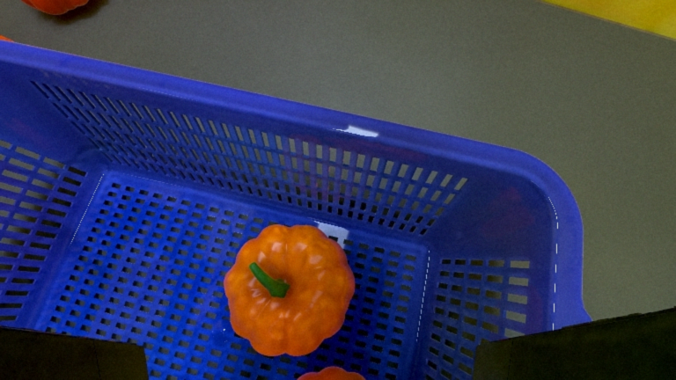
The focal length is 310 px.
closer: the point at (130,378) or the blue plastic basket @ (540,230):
the point at (130,378)
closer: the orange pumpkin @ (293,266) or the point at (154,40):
the orange pumpkin @ (293,266)
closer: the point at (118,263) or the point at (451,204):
the point at (451,204)
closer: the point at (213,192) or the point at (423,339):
the point at (423,339)
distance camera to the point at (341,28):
0.285m
